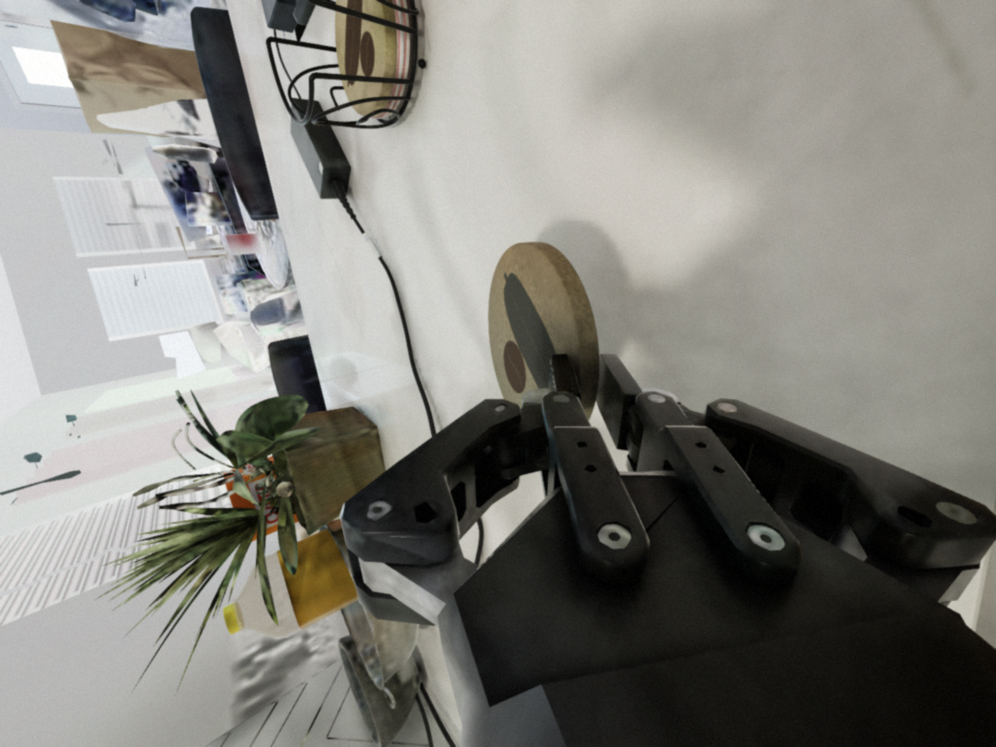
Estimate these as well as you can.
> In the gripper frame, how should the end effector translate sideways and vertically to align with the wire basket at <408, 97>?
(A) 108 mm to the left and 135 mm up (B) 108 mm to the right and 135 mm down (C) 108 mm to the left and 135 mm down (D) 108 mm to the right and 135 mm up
A
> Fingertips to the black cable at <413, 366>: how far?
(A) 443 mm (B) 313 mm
B
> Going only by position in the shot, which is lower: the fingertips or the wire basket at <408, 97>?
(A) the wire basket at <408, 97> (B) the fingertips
B
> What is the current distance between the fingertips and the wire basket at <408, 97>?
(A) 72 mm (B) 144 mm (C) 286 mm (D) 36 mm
C
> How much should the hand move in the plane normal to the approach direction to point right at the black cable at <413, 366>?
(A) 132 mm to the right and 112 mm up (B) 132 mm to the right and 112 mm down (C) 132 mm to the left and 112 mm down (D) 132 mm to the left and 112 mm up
C
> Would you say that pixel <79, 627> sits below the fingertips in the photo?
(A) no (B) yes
B
